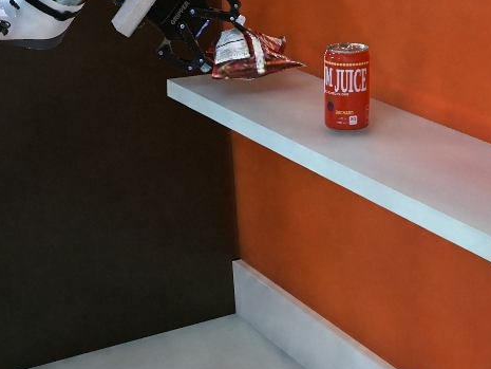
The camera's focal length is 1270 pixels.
Not the length, the width: how wide is the juice can near (x=348, y=100)? 0.06 m
Check the length of the juice can near (x=348, y=100). 0.12 m
